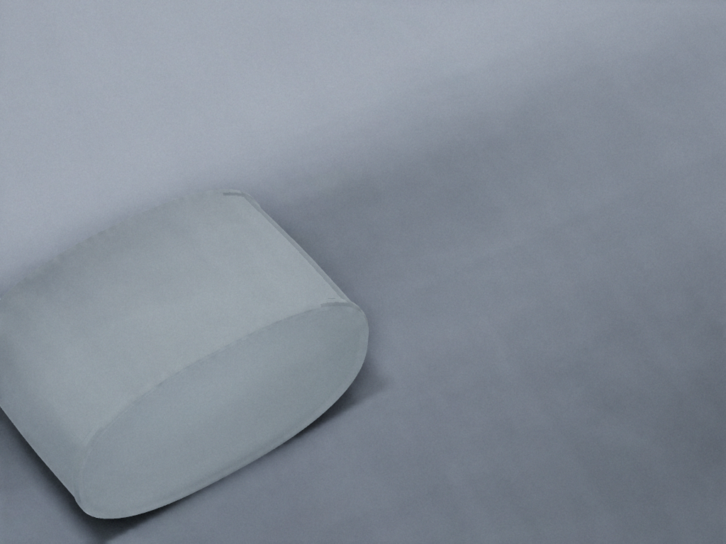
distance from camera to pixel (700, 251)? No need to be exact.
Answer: 57 cm
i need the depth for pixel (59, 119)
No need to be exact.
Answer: 60 cm
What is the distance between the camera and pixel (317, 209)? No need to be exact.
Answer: 58 cm
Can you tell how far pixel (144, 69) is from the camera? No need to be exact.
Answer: 61 cm
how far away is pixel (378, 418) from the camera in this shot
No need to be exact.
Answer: 54 cm
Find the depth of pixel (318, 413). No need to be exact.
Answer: 53 cm
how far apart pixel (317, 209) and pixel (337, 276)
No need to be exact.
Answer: 2 cm
